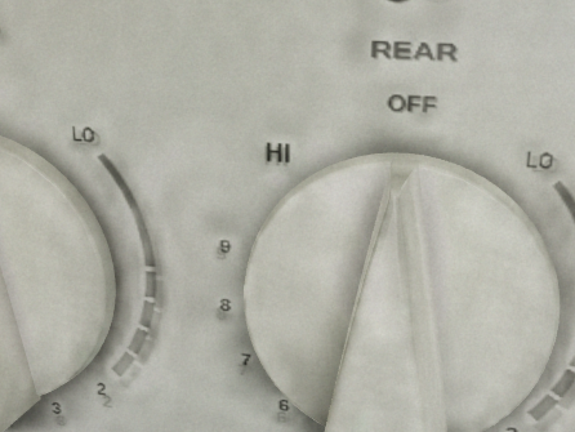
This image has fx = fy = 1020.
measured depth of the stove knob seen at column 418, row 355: 5.6 inches
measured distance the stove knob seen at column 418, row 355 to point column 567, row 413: 1.5 inches
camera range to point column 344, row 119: 6.2 inches
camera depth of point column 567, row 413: 6.5 inches
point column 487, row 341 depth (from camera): 6.1 inches
